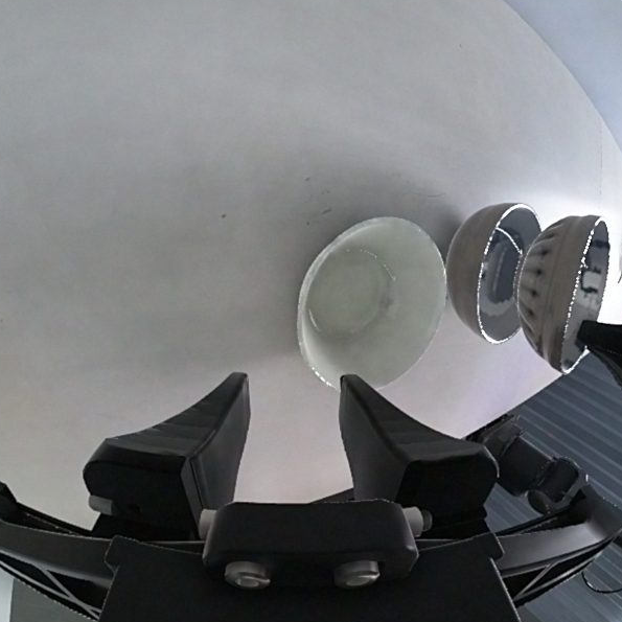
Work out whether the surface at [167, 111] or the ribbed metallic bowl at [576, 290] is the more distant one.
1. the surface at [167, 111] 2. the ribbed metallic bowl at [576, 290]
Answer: 2. the ribbed metallic bowl at [576, 290]
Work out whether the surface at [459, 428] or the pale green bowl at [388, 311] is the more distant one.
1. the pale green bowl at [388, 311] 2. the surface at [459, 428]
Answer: 2. the surface at [459, 428]
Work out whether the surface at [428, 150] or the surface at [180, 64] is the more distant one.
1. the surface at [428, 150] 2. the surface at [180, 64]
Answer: 1. the surface at [428, 150]
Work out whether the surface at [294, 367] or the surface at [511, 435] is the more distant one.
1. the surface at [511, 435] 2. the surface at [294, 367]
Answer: 1. the surface at [511, 435]
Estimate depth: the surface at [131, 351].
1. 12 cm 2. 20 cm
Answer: 2. 20 cm
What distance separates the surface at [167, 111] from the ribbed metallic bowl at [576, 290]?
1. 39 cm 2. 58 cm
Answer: 1. 39 cm
